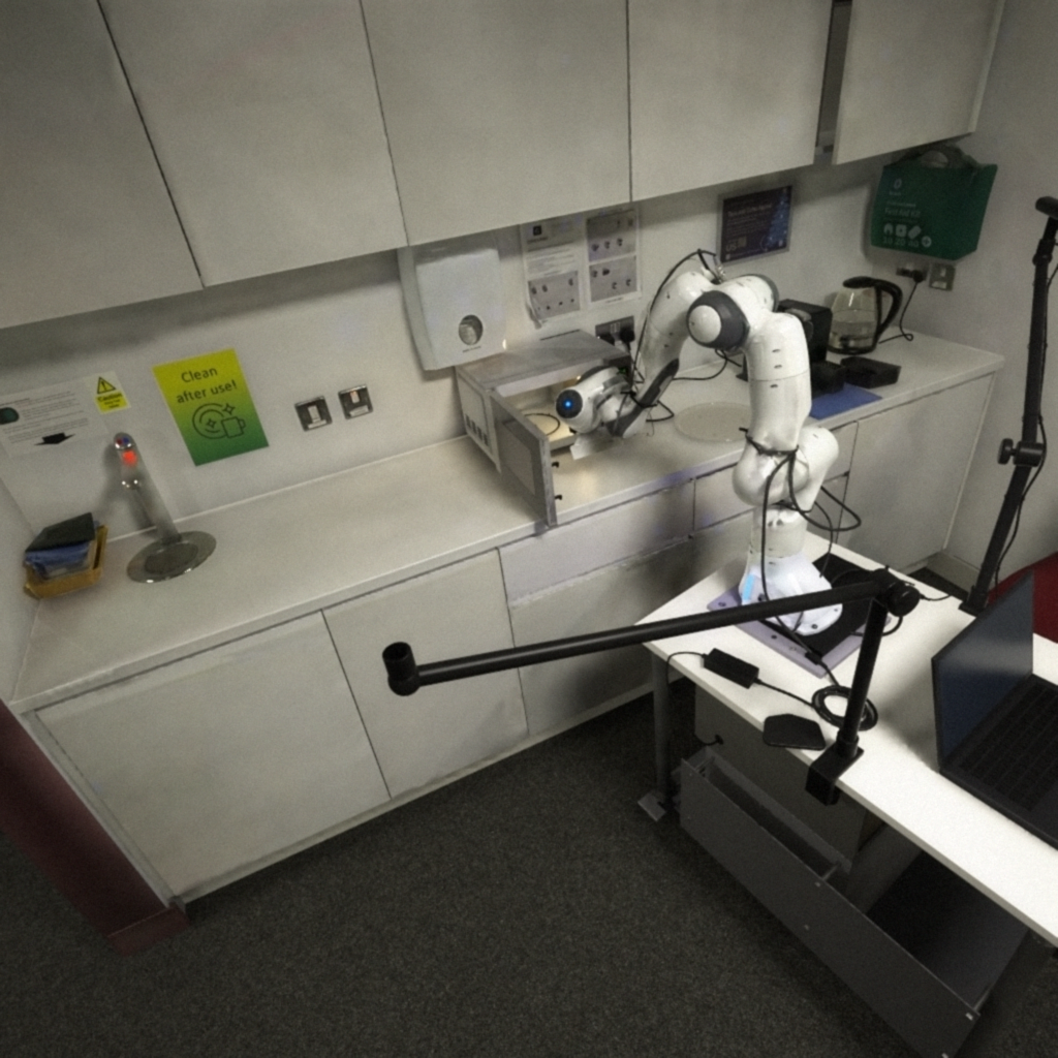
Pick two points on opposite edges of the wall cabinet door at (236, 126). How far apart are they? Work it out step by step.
Actual span ≈ 44.5 cm
Opposite edges: (151, 143), (379, 98)
Span in pixels = √((379 − 151)² + (143 − 98)²) = 232 px
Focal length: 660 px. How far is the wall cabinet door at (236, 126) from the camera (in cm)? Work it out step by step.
Distance = focal length × actual span / span in pixels = 660 × 44.5 / 232 = 126.6 cm
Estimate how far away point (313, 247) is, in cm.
144.2
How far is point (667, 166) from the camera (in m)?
1.69
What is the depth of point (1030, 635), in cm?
123.7
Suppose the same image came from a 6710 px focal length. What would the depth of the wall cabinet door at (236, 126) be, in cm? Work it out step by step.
Distance = focal length × actual span / span in pixels = 6710 × 44.5 / 232 = 1287.0 cm
